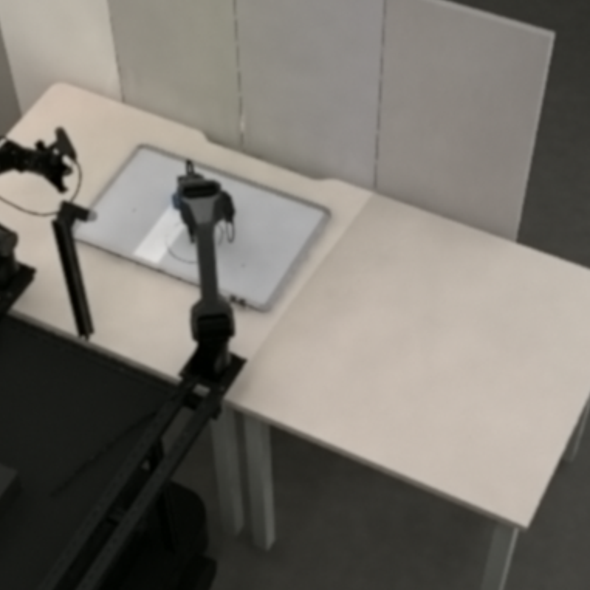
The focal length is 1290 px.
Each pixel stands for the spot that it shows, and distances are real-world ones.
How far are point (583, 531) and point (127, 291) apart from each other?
143.6 cm

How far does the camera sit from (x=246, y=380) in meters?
3.022

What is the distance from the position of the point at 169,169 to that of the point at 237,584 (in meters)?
1.140

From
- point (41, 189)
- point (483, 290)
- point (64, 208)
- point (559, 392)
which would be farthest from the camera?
point (41, 189)

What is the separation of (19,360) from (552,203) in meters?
2.083

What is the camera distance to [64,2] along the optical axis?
135.85 inches

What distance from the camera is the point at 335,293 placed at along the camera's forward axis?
318.6 cm

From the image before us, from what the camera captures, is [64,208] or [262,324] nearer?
[64,208]

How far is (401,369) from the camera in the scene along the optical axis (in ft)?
9.963

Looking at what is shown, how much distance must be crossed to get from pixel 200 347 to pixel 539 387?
0.791 metres

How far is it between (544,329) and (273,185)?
81.3 centimetres

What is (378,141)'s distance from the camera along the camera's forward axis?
326.9cm

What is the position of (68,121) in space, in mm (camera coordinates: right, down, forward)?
(-629, -482, 3591)

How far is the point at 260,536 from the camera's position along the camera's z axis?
3493 mm

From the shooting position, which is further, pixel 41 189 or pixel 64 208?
pixel 41 189

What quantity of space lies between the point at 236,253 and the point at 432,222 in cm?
51.2

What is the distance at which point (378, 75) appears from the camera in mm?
3107

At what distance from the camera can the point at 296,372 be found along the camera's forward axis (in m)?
3.034

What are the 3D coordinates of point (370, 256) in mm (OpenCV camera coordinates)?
(190, -97, 3261)

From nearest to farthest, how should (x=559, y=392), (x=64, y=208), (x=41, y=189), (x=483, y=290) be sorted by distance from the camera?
(x=64, y=208), (x=559, y=392), (x=483, y=290), (x=41, y=189)

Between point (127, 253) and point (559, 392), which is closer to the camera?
point (559, 392)

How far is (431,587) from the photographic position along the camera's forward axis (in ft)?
11.427

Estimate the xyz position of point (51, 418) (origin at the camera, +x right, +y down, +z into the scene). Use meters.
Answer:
(-0.552, 0.281, 2.904)
